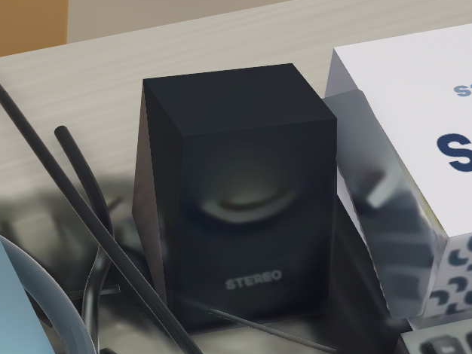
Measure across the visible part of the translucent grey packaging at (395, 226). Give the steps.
Physical span ≈ 11.0 cm
Opposite edges: (348, 91), (424, 306)
Span in the image = √((424 - 348)² + (306 - 91)²) = 228 px
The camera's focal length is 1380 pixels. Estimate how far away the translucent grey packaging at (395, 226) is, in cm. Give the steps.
Depth = focal length × physical span / span in the image = 1380 × 11.0 / 228 = 66.6 cm
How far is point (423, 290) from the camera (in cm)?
65.3
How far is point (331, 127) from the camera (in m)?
0.647
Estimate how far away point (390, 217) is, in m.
0.642
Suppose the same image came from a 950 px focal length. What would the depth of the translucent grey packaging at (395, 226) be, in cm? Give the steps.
Depth = focal length × physical span / span in the image = 950 × 11.0 / 228 = 45.8 cm
